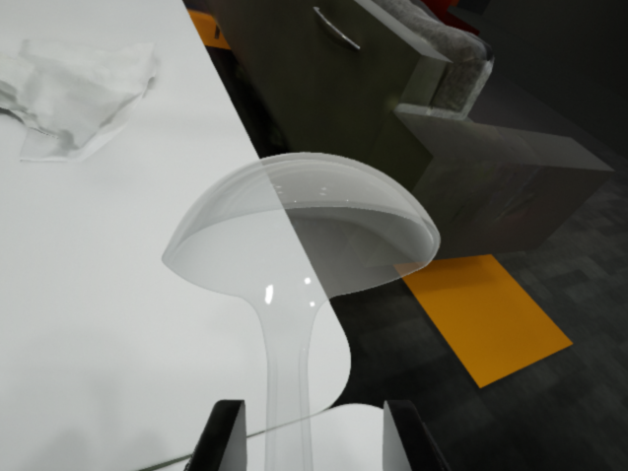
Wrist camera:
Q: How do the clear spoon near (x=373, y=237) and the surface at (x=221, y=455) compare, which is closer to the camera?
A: The surface at (x=221, y=455)
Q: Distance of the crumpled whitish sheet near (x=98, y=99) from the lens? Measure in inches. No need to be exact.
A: 16 inches
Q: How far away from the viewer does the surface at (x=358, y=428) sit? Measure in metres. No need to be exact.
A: 0.24 metres
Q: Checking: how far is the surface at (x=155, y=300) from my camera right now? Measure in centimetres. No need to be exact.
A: 26 centimetres
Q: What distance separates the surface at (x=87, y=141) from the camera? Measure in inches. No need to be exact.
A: 14 inches
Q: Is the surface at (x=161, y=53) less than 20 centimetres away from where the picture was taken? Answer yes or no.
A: No
